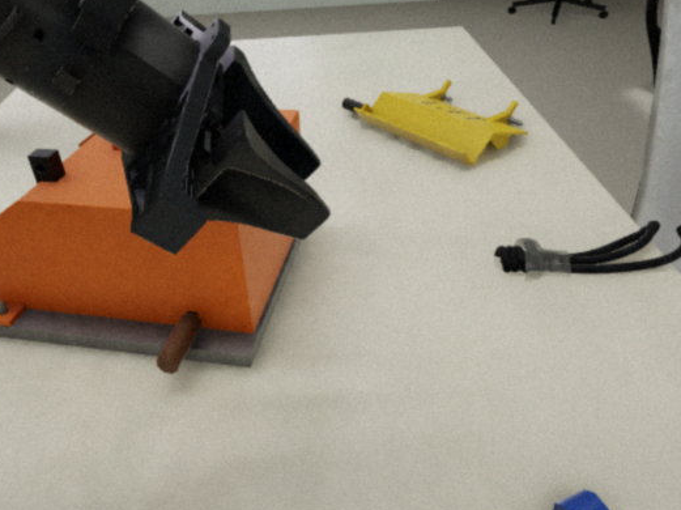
The picture puts the yellow angled plate seen at [456, 135] at a depth of 0.66 metres.
The picture puts the dark brown cylinder seen at [174, 349] at a depth of 0.39 metres.
The picture puts pixel [83, 3] at a depth of 0.21 metres.
The picture puts pixel [156, 484] at a depth of 0.34 metres.
The picture puts pixel [297, 260] at a depth of 0.51 metres.
